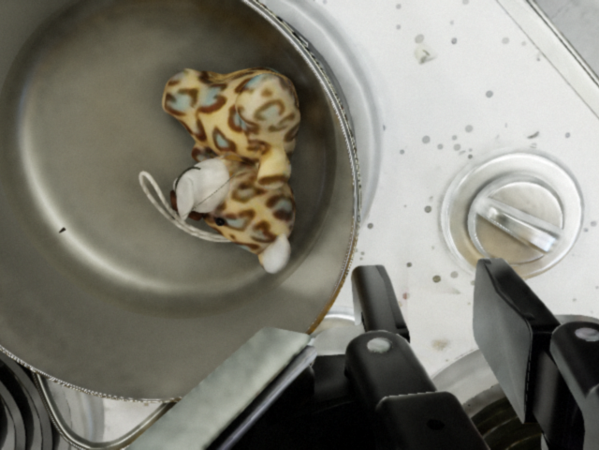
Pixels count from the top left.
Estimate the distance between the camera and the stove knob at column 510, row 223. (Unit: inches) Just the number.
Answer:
9.9
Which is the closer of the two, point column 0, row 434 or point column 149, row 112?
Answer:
point column 149, row 112
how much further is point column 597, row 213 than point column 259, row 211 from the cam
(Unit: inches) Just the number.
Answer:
2.0
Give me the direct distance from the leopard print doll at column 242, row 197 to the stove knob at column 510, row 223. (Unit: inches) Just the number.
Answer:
4.0
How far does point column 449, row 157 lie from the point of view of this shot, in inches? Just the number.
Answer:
10.5
